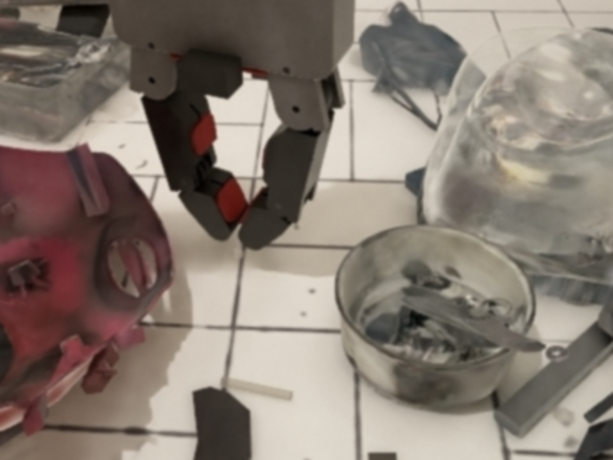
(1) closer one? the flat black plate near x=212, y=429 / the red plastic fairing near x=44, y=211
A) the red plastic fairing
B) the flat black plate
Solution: B) the flat black plate
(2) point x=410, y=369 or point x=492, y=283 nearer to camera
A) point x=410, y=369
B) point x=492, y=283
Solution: A) point x=410, y=369
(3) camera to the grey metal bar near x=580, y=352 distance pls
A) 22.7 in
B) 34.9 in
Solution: A) 22.7 in
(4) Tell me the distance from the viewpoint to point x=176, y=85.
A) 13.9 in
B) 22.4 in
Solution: B) 22.4 in
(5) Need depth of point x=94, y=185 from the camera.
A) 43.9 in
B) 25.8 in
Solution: B) 25.8 in
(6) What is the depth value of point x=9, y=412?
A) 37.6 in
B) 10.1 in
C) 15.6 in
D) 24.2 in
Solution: C) 15.6 in
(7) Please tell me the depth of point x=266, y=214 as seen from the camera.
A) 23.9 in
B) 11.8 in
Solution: A) 23.9 in
